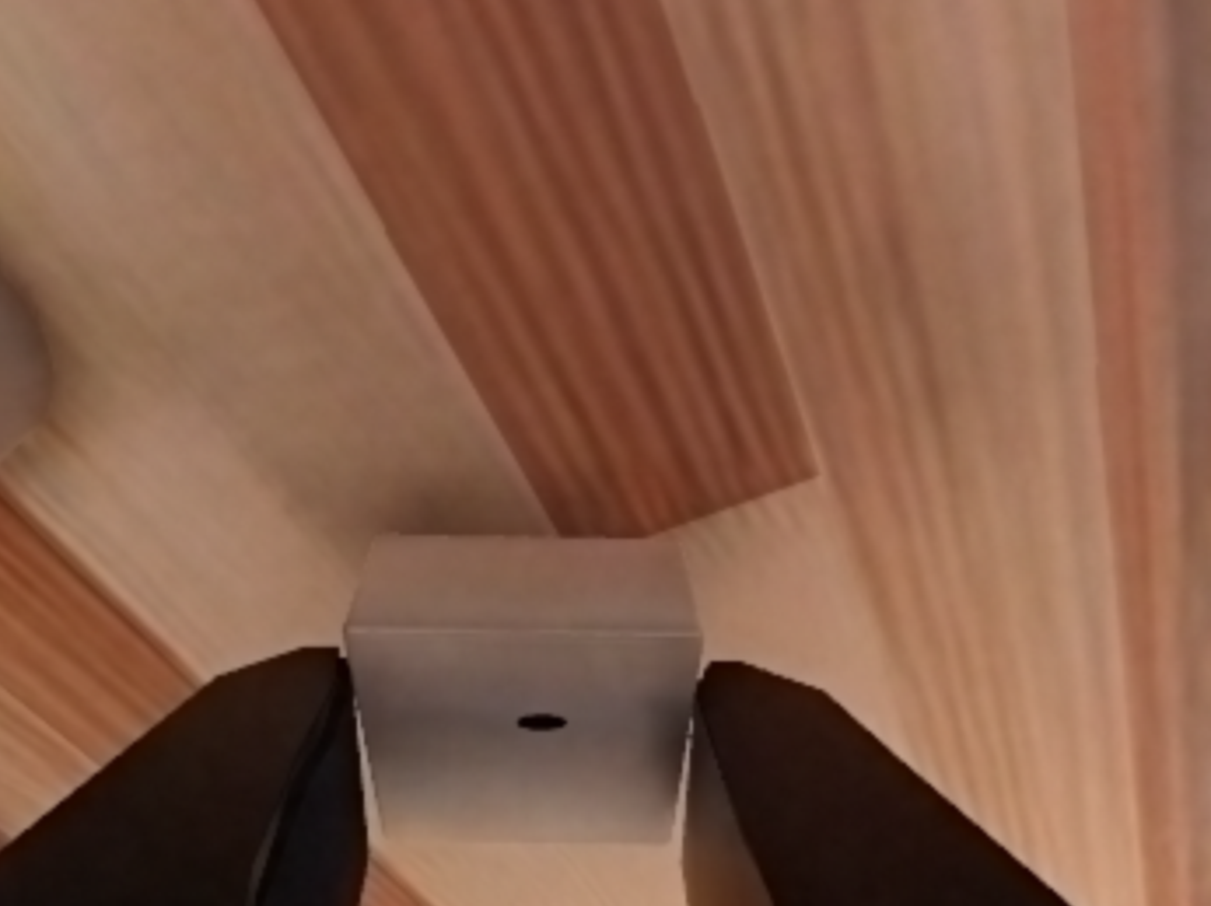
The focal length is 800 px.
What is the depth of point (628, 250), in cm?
7.9
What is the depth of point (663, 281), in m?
0.08
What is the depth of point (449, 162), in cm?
7.5
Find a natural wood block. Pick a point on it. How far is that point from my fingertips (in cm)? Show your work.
Where the fingertips would meet: pixel (524, 747), depth: about 7.6 cm
Natural wood block: pixel (533, 687), depth: about 6.9 cm
Ahead = object depth - fingertip depth = 6.9 - 7.6 = -0.7 cm
Right of the fingertips: about 0.1 cm
Down from the fingertips: about -0.7 cm
Straight-line distance = sqrt(ahead^2 + right^2 + down^2) = sqrt((-0.7)^2 + 0.1^2 + (-0.7)^2) = 1.0 cm
